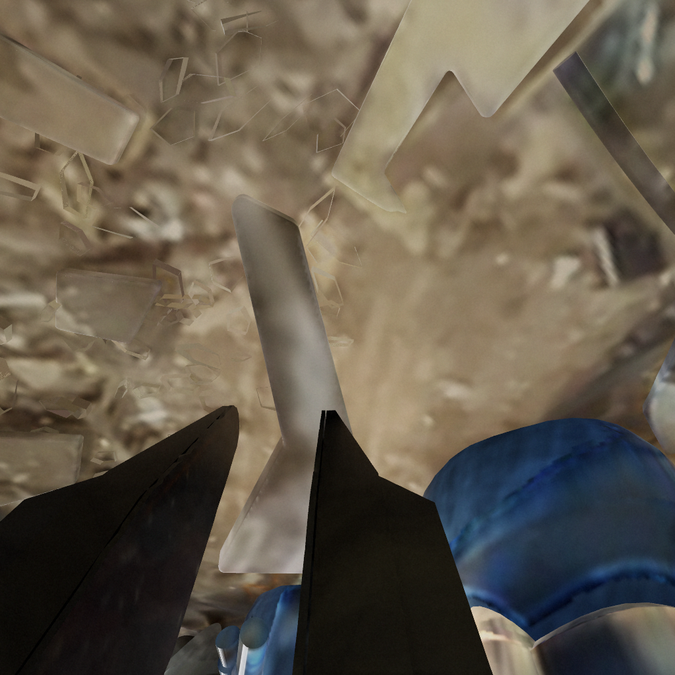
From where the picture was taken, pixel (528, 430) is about 14.3 cm away.
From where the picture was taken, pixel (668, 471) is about 13.0 cm away.
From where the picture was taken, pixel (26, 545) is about 3.3 cm away.
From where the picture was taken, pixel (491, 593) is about 12.3 cm away.
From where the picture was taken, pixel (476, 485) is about 13.8 cm away.
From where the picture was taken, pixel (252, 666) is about 16.8 cm away.
